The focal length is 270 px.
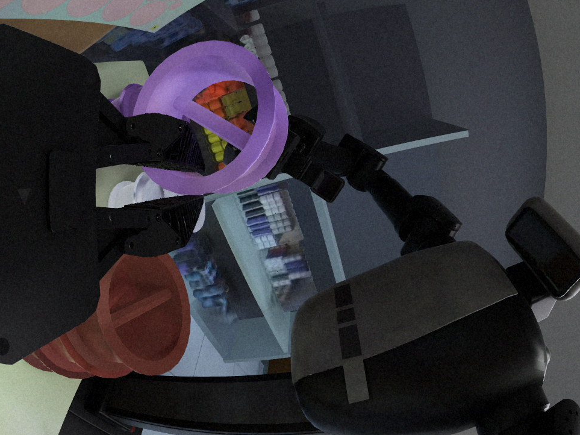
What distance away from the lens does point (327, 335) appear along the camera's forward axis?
0.325m

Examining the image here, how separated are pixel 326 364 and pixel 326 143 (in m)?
0.499

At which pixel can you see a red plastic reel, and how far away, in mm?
[36, 360], 188 mm

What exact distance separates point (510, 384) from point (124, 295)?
1.496ft

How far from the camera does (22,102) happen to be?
3.8 cm

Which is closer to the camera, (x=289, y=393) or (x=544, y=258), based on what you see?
(x=544, y=258)

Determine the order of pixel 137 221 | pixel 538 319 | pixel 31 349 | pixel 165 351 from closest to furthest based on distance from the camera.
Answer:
1. pixel 31 349
2. pixel 137 221
3. pixel 165 351
4. pixel 538 319

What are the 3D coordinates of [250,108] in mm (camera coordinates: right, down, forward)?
(-199, -539, 1278)

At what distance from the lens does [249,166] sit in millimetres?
173

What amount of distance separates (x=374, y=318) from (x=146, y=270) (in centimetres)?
26.9

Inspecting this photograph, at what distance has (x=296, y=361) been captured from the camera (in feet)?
1.046

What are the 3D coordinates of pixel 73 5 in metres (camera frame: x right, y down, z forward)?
(-0.184, -0.179, 0.129)

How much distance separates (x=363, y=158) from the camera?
721 mm

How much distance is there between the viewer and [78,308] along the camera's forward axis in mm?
61

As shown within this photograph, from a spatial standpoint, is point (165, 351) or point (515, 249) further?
point (515, 249)

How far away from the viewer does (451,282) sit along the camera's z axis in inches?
12.18

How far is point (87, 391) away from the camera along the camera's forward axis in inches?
21.20

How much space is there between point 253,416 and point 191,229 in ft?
1.612
